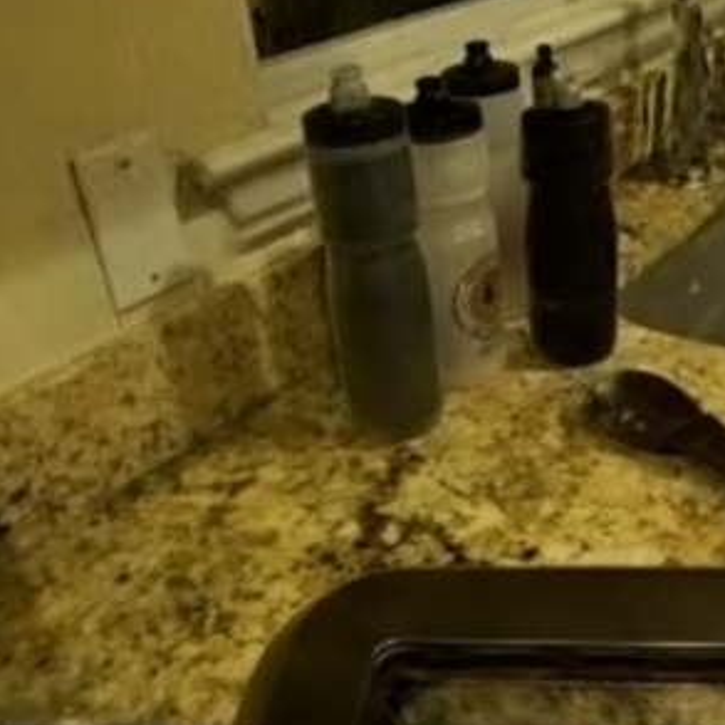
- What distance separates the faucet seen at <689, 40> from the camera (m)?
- Around 1.007 m.
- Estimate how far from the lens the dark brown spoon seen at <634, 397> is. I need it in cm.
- Around 64.7 cm.
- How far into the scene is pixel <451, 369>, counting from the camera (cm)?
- Around 70.1 cm.
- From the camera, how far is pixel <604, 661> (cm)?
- Around 22.1 cm.
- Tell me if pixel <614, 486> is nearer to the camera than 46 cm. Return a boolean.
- False
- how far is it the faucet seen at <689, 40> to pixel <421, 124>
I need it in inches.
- Around 21.7 in.
